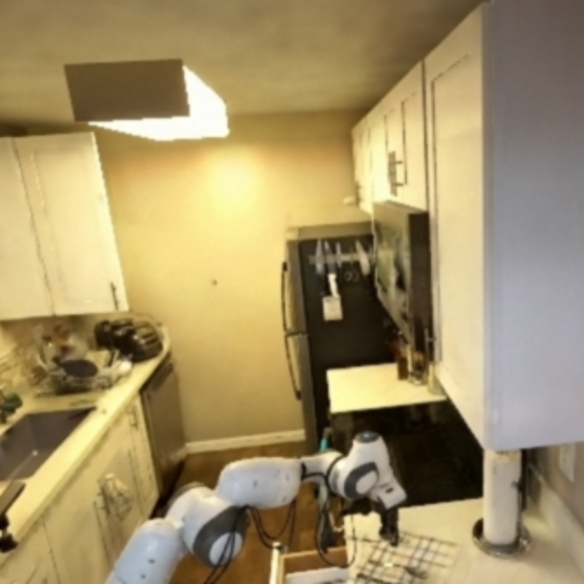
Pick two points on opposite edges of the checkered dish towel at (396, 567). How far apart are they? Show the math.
Actual size ≈ 25.2 cm
Opposite edges: (363, 557), (446, 583)
Apparent size = sqrt((446 - 363)^2 + (583 - 557)^2) = 87 px
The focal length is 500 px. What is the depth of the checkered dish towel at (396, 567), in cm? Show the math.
Depth = focal length * actual size / apparent size = 500 * 25.2 / 87 = 144.8 cm
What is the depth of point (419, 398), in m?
2.471
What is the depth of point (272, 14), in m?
1.313
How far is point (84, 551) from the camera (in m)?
2.188
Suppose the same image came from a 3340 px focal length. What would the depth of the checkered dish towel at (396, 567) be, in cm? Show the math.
Depth = focal length * actual size / apparent size = 3340 * 25.2 / 87 = 967.4 cm
